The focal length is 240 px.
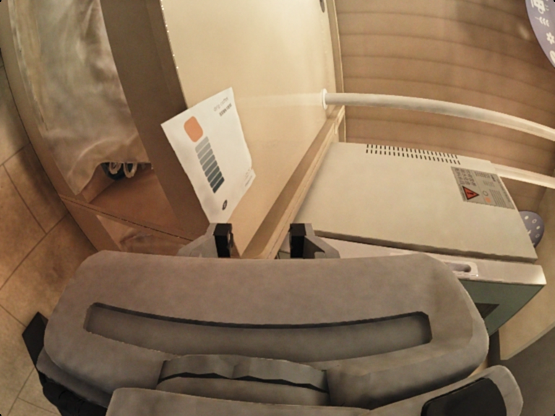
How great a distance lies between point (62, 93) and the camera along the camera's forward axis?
330mm

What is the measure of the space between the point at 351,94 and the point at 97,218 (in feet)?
2.453

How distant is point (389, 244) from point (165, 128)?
1.044 feet

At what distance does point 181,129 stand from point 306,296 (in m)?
0.151

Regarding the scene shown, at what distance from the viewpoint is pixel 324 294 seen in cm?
9.0

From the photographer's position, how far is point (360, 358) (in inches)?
2.52

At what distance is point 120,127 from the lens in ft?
1.262

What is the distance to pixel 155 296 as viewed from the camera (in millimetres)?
86

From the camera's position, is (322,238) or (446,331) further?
(322,238)

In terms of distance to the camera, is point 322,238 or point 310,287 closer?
point 310,287

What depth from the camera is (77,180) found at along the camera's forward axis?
1.447 ft

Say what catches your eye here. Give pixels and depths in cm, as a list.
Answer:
- white packet (213, 166): 20.7 cm

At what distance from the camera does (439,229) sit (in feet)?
1.024

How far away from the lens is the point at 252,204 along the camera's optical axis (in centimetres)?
29.7

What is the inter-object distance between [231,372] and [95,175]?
663mm

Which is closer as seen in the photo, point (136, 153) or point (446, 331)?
point (446, 331)

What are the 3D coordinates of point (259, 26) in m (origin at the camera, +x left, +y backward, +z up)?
(0.023, -0.244, 0.234)

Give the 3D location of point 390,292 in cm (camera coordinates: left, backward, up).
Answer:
(-4.8, -8.9, -3.6)
